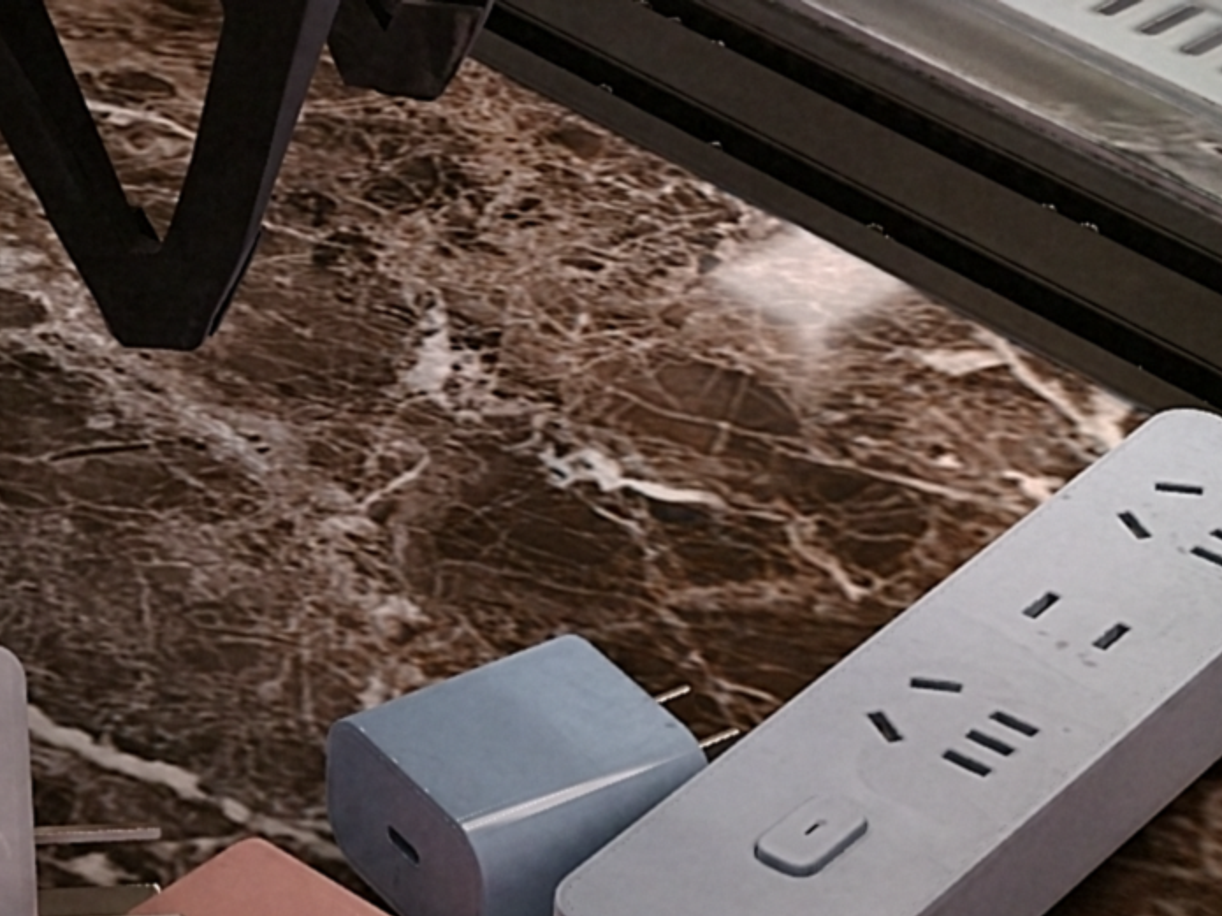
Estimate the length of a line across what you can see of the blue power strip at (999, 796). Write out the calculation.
True span ≈ 4.9 cm
Opposite edges: (873, 636), (1072, 889)
Apparent span = √((1072 − 873)² + (889 − 636)²) = 322 px
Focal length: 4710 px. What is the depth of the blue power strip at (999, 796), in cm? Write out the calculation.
Depth = focal length × true span ÷ apparent span = 4710 × 4.9 ÷ 322 = 71.7 cm
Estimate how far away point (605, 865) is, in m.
0.672
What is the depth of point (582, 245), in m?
0.868
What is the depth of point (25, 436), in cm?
81.0
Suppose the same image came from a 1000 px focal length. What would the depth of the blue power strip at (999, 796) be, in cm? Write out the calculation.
Depth = focal length × true span ÷ apparent span = 1000 × 4.9 ÷ 322 = 15.2 cm
